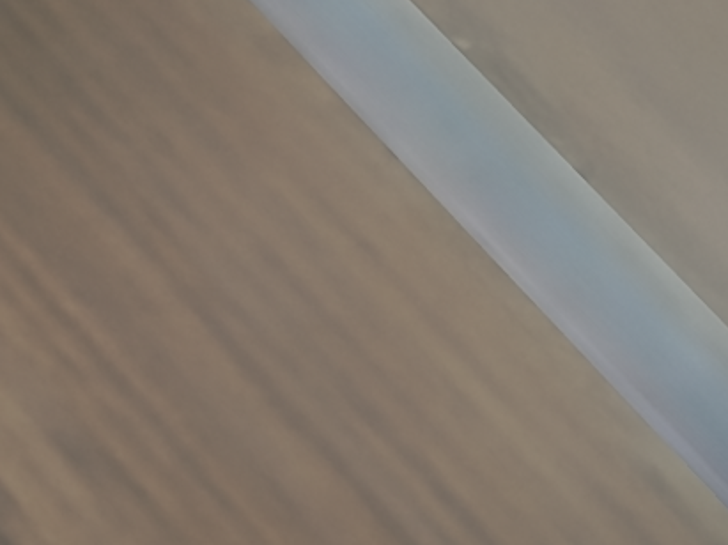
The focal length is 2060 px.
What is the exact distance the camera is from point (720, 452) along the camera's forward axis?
24.2 cm

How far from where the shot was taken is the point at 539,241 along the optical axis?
25.2 cm

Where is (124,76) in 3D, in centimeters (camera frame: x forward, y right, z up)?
(25.1, -2.9, 2.4)

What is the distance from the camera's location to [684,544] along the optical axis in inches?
9.24

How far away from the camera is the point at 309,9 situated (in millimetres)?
263

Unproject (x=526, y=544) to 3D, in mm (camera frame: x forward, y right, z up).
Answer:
(230, 18, -30)

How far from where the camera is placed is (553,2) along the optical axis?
273 millimetres

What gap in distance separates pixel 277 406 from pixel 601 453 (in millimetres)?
38

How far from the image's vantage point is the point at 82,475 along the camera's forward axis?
0.221 metres

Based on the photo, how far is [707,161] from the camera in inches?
10.43

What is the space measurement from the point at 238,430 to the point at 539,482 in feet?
0.114

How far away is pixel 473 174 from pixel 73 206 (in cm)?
5.0

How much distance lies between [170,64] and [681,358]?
7.1 cm

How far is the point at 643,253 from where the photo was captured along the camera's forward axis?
0.255 m

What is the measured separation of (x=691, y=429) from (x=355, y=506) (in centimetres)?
4.3

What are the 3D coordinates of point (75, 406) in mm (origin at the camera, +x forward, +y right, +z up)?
(226, -32, -15)

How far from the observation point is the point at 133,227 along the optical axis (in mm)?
240
